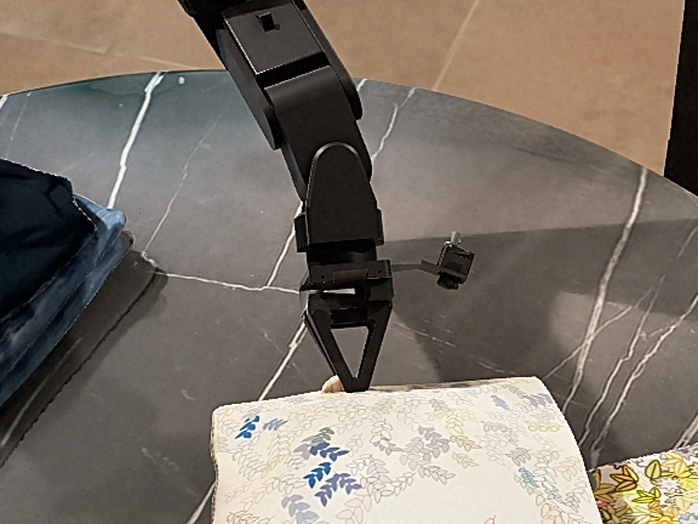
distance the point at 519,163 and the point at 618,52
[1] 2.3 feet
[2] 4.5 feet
2
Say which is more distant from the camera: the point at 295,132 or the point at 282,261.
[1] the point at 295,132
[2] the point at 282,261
2
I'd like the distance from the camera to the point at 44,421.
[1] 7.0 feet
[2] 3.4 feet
1
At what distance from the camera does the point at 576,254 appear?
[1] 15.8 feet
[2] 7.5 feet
2
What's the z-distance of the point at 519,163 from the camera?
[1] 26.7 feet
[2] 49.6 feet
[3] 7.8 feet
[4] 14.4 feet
3
